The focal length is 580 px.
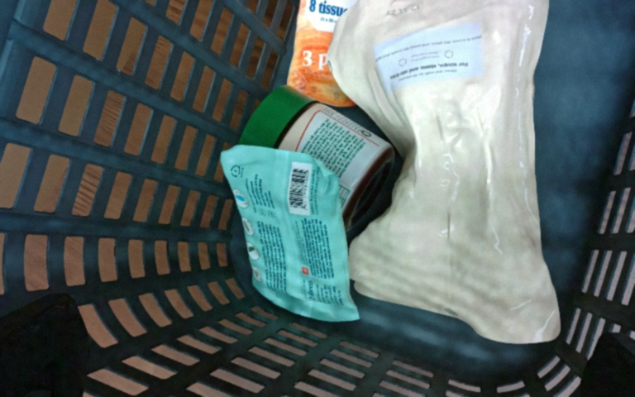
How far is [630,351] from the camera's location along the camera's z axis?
8.9 centimetres

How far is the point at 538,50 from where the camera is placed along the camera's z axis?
31.6 centimetres

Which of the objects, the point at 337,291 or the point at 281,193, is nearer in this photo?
the point at 281,193

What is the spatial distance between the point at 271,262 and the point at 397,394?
118mm

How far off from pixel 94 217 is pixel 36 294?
0.160 feet

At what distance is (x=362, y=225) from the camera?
40.6 cm

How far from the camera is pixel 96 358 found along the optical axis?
0.249 m

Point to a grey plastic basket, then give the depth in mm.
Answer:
[603,96], 375 mm

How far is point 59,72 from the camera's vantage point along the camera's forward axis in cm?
24.2

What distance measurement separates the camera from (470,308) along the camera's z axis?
35.4cm

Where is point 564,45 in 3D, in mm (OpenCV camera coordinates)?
(163, -101, 384)

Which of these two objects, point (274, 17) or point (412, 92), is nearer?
point (412, 92)

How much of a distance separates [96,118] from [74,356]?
19.6cm

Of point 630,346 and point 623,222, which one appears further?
point 623,222

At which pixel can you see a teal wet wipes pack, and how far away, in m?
(315,251), 0.348 m

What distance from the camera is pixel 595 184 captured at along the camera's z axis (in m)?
0.367

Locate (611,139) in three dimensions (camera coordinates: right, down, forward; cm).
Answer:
(18.5, -3.7, 36.5)

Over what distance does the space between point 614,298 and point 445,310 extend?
107 millimetres

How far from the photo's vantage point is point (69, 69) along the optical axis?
24.7cm
